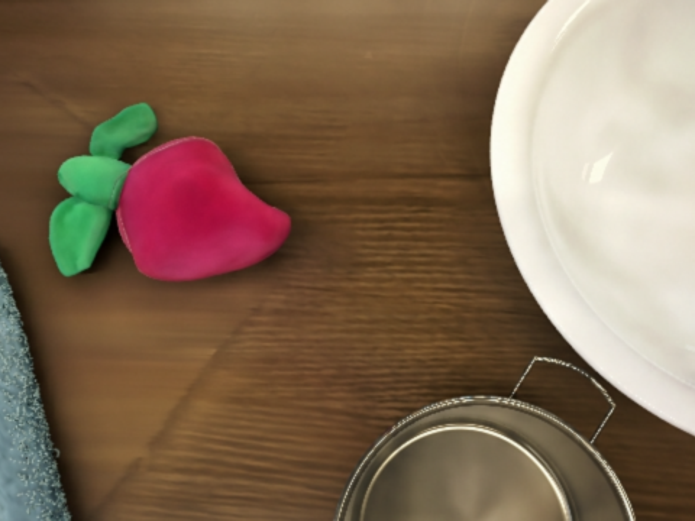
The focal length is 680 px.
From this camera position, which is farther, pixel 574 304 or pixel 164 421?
pixel 164 421

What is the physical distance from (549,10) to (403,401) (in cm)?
16.6

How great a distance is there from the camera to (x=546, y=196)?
278 mm

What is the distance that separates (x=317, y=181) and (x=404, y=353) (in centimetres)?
9.0

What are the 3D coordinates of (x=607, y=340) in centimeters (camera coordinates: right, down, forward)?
(8.5, 2.6, 21.9)

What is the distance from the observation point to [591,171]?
302mm

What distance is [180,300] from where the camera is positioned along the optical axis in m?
0.304

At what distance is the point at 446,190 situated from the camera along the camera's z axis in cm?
31.2

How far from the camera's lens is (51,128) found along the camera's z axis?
33.3 centimetres

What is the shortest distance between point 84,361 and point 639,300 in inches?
9.48

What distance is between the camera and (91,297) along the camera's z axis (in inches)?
12.08

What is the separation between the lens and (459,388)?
0.937 feet

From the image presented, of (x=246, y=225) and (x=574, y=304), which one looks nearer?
(x=574, y=304)

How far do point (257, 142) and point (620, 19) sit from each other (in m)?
0.168

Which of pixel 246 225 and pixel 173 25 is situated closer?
pixel 246 225

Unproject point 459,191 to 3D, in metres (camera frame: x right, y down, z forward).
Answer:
(0.052, -0.032, 0.311)

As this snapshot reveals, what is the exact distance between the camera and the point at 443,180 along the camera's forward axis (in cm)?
31.4

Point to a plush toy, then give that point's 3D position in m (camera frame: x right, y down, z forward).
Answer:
(190,209), at (-0.063, -0.020, 0.273)
